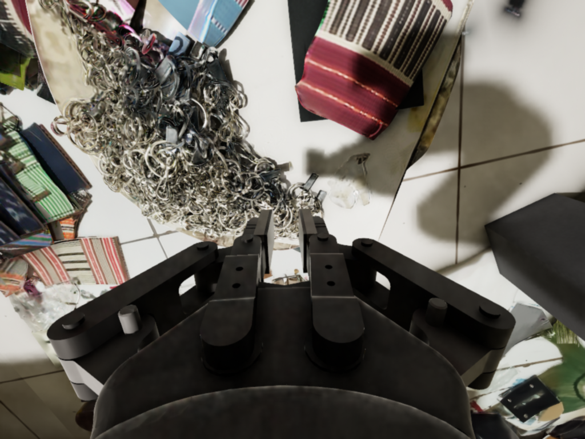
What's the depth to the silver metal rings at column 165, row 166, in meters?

0.224 m

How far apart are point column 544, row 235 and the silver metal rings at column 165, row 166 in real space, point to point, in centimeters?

60.1 cm

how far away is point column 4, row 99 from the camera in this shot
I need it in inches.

17.0 in

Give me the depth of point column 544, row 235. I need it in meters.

0.462 m

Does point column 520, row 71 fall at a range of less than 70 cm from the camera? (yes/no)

yes

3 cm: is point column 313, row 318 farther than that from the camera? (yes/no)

yes

